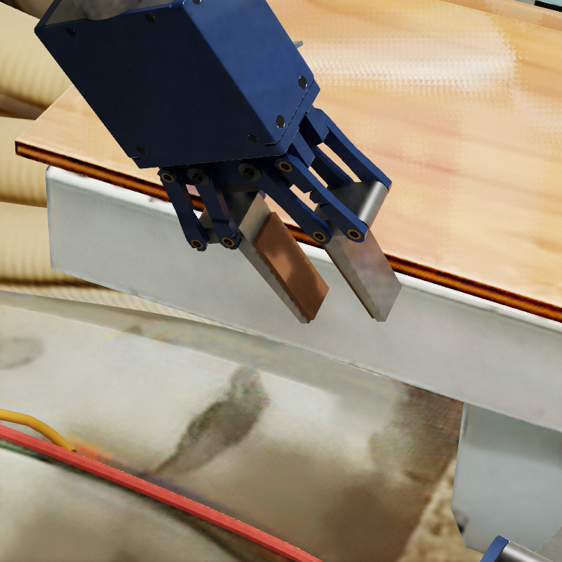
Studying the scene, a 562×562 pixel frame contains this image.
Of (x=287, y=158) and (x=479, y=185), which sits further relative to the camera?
(x=479, y=185)

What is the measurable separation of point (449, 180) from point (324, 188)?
0.460ft

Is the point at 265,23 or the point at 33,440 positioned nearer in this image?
the point at 265,23

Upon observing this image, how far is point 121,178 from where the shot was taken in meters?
0.843

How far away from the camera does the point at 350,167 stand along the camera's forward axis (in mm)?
744

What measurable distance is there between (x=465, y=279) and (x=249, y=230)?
10.0 cm

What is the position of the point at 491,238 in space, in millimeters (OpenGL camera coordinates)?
(98, 20, -812)

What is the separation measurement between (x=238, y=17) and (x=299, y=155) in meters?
0.065

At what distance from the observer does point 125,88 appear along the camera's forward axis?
711 millimetres

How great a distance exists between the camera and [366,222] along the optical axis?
73.2 cm

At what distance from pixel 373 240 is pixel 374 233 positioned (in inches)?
1.52

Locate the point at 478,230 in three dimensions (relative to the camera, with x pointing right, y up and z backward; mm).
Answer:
(92, 24, -816)

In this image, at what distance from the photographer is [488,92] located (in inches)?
35.76

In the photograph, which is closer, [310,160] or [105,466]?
[310,160]

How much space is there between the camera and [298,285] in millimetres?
800

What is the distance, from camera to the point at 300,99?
0.712m

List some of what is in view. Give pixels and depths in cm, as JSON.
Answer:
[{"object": "red hose", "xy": [21, 440], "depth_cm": 199.1}]

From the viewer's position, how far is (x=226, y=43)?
67.6cm
